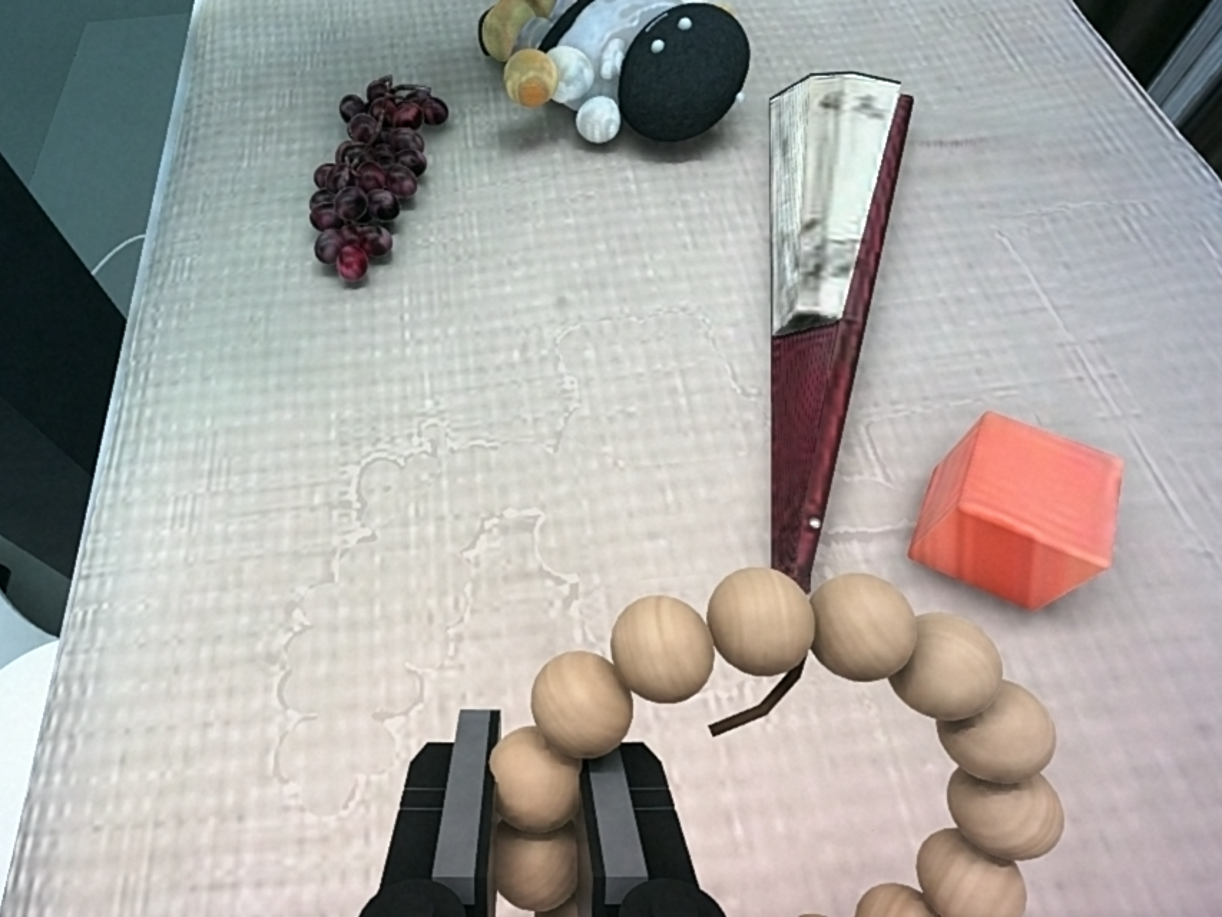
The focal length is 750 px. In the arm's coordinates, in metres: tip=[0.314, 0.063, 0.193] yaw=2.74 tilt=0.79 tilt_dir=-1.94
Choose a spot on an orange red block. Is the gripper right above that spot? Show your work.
Orange red block: at (1053, 517)
Where the gripper would land: (546, 842)
Gap right in the picture ≈ 0.188 m
Gap up in the picture ≈ 0.103 m
Picture right, in the arm's axes = (cos(yaw), sin(yaw)) = (cos(2.74), sin(2.74)) = (-0.920, 0.391)
Picture up, in the arm's axes = (-sin(yaw), cos(yaw)) = (-0.391, -0.920)
Move = gap right * picture right + gap up * picture up = 0.188 * (-0.920, 0.391) + 0.103 * (-0.391, -0.920) = (-0.213, -0.021) m
Target = tip + move = (0.314, 0.063) + (-0.213, -0.021) = (0.101, 0.042) m
Distance to move = sqrt((-0.213)^2 + (-0.021)^2) = 0.214 m
Lined up (within 0.02 m)? 0.214 >= 0.02, so no
